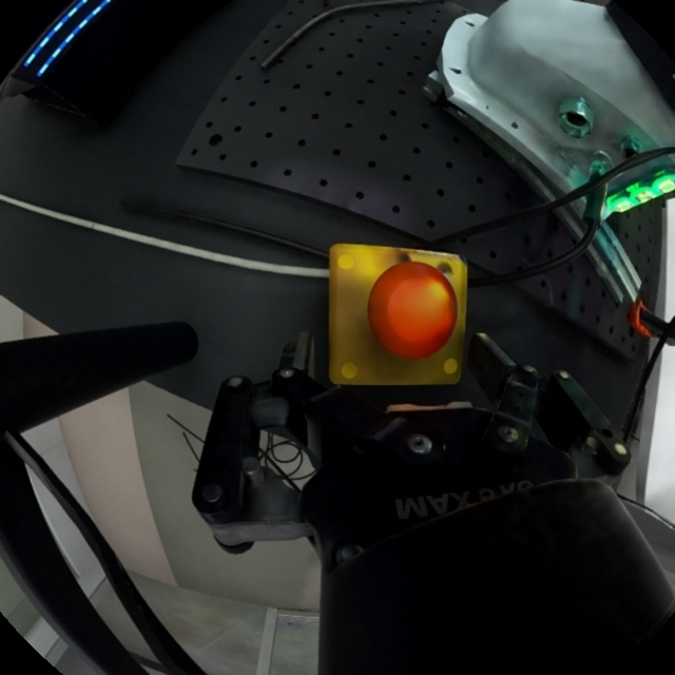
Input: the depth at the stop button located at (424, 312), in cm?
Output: Around 11.0 cm
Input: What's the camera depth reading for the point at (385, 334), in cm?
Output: Around 11.4 cm
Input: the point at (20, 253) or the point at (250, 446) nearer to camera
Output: The point at (250, 446)
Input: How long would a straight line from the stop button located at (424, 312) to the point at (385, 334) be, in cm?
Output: Around 1.7 cm
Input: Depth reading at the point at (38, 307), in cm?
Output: Around 19.2 cm
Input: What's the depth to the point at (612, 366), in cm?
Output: Around 21.0 cm
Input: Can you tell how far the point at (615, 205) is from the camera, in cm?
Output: Around 13.9 cm
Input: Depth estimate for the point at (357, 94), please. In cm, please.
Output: Around 17.2 cm
